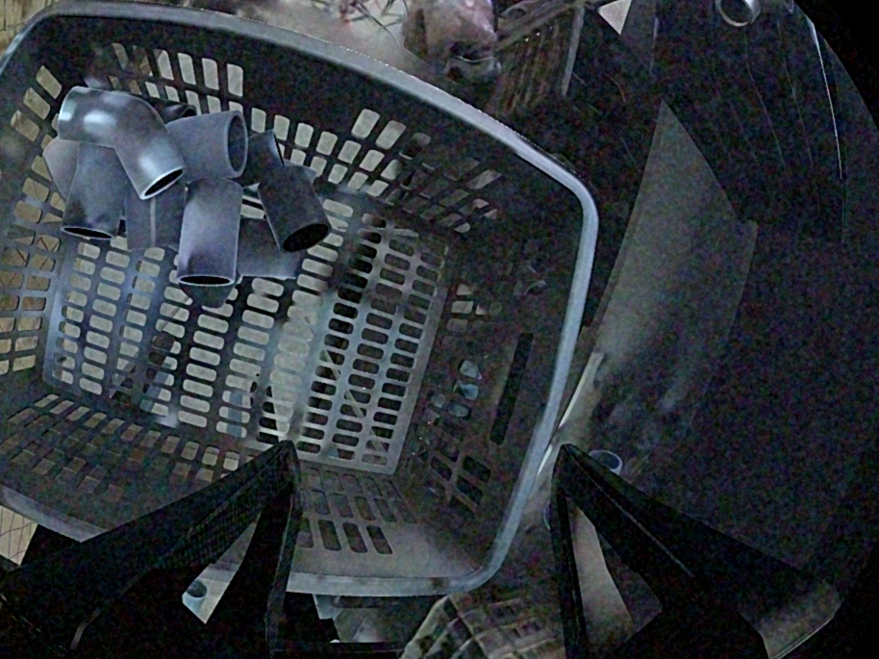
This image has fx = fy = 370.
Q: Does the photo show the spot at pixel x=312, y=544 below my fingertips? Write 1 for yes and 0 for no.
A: 1
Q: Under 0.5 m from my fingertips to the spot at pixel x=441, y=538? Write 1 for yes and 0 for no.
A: 1
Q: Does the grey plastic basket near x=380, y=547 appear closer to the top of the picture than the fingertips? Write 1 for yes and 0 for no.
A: 0
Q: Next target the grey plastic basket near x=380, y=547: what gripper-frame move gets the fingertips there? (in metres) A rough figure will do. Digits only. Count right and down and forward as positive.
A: -0.03, 0.18, 0.08
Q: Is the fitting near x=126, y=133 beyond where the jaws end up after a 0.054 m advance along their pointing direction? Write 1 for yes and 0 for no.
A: 1
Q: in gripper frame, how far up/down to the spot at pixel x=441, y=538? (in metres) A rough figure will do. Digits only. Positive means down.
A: 0.19
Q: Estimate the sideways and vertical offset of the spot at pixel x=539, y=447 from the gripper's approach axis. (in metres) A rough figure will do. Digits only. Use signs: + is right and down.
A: 0.08, 0.09
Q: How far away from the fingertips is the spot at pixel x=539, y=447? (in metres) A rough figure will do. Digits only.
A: 0.16
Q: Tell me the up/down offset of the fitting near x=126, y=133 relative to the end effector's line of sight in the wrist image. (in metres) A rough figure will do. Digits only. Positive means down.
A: -0.12
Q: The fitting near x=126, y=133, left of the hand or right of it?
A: left
